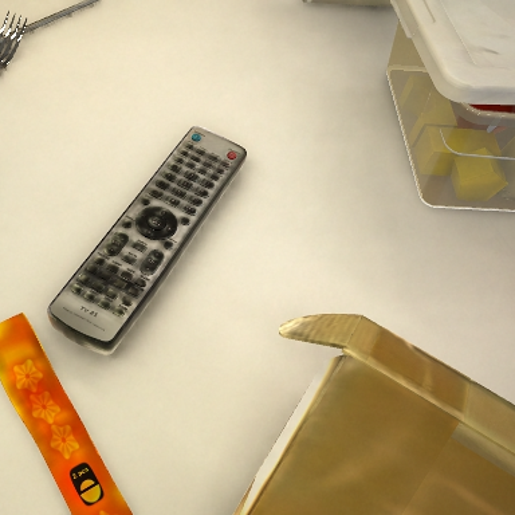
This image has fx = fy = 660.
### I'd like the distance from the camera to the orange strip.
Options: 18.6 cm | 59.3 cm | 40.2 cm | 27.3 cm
40.2 cm

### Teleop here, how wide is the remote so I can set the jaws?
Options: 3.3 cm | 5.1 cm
5.1 cm

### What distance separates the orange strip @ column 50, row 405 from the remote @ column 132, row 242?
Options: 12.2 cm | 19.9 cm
12.2 cm

